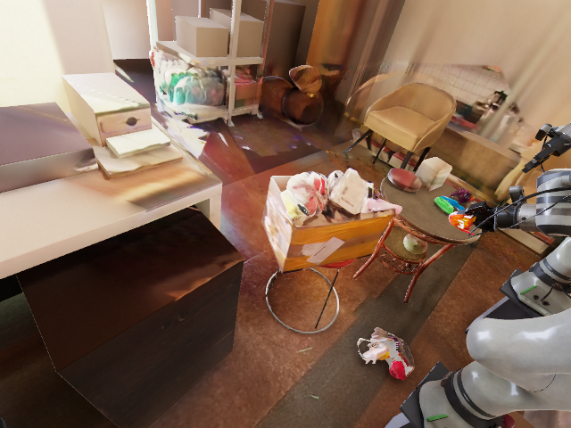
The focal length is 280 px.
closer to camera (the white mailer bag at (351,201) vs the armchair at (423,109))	white mailer bag
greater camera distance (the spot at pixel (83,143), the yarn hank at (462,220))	yarn hank at (462,220)
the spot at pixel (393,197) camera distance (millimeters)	1271
